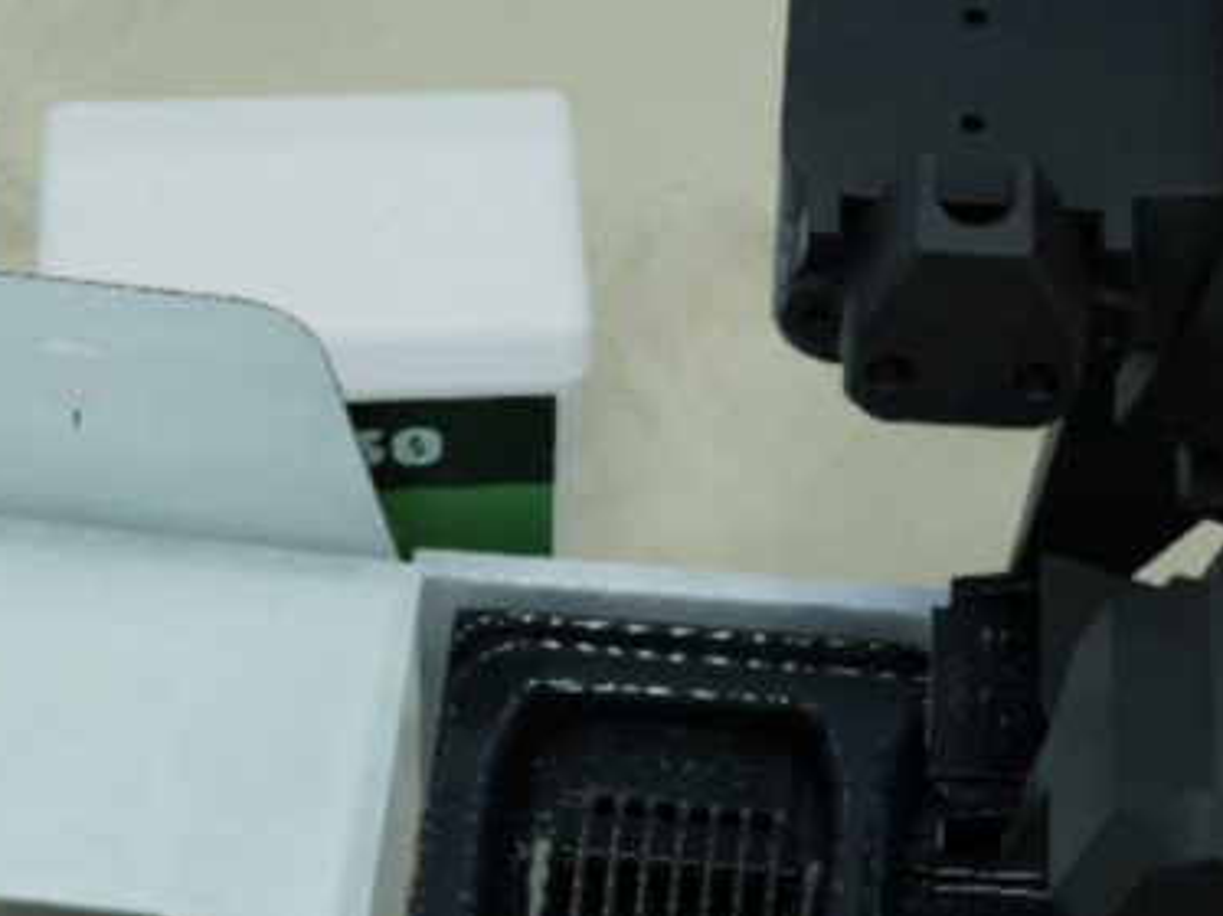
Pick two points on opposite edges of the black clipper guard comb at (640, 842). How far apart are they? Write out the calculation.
Actual span: about 4.6 cm
Endpoints: (526, 842), (823, 842)
Span in pixels = 823 - 526 = 297 px
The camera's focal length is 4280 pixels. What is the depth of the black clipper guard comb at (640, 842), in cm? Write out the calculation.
Depth = focal length * actual span / span in pixels = 4280 * 4.6 / 297 = 66.3 cm
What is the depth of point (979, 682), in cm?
63.5
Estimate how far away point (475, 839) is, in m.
0.66
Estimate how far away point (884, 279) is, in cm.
51.2
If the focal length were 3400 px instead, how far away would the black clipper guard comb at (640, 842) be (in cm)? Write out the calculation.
Depth = focal length * actual span / span in pixels = 3400 * 4.6 / 297 = 52.7 cm
